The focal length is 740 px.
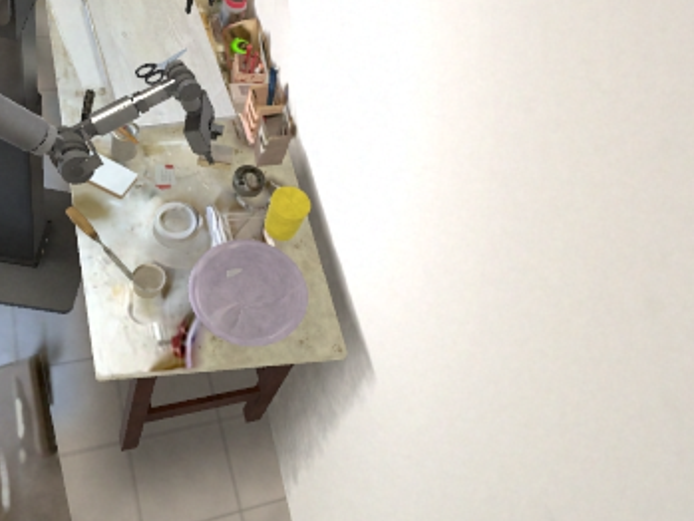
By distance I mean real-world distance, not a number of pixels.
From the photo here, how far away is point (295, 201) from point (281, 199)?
3.8 centimetres

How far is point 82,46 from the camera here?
2.16m

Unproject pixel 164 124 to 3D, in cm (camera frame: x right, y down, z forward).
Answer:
(-51.6, -38.1, 205.3)

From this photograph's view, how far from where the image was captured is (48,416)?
2.39 metres

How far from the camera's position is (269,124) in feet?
6.95

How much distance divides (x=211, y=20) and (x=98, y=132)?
2.543 ft

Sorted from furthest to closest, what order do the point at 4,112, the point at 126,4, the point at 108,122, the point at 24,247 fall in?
the point at 24,247 → the point at 126,4 → the point at 108,122 → the point at 4,112

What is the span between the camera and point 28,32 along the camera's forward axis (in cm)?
183.2

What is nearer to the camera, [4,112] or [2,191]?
[4,112]

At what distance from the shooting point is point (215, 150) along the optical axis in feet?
6.85

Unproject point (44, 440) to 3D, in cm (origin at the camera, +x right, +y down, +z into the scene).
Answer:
(-94.1, 55.2, 235.5)

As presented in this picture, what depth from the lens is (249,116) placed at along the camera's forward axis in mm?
2163

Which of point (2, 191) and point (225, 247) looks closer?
point (225, 247)

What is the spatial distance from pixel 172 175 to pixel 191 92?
1.065 feet

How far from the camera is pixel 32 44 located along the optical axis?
1903 millimetres

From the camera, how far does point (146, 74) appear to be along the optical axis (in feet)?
6.91

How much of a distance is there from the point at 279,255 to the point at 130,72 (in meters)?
0.72
